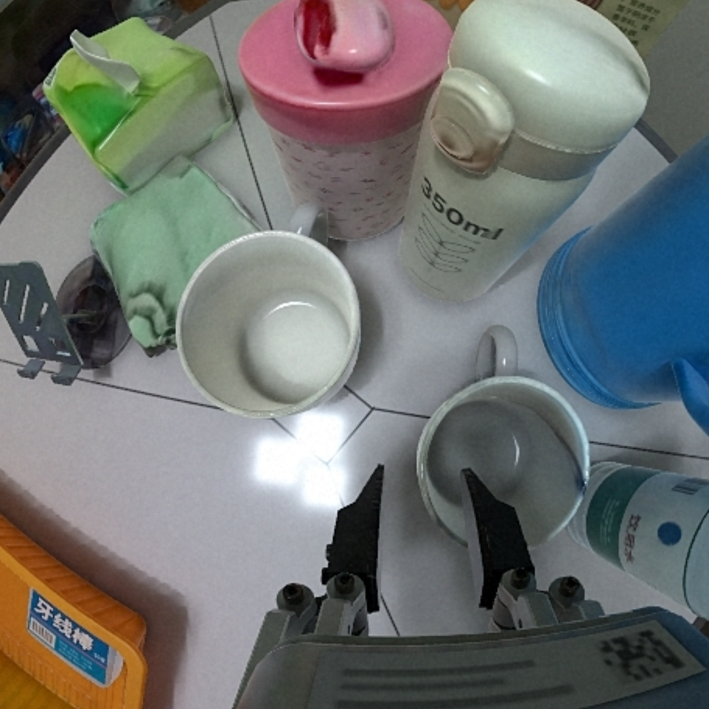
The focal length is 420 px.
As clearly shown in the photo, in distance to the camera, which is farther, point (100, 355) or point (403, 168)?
point (100, 355)

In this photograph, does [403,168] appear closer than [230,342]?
Yes

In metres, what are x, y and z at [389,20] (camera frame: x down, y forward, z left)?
(-0.123, 0.119, -0.008)

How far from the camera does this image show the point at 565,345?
0.221 m

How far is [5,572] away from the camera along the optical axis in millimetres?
231

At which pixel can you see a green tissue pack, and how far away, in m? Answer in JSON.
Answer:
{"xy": [132, 83], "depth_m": 0.180}

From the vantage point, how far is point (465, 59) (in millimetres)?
86

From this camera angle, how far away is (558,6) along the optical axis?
7.7cm

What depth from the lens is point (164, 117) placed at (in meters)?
0.220

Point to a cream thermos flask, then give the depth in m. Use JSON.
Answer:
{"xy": [535, 94], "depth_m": 0.078}

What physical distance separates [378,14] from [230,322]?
16.6cm

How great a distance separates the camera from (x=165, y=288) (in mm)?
232

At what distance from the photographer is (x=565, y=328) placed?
216mm

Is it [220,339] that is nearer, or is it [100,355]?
[220,339]

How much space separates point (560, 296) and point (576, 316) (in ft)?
0.070

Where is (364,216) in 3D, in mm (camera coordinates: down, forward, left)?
(-76, 221, -4)

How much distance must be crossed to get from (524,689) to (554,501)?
19.2cm

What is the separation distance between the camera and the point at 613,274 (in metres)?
0.161

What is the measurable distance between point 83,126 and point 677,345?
33.7 centimetres
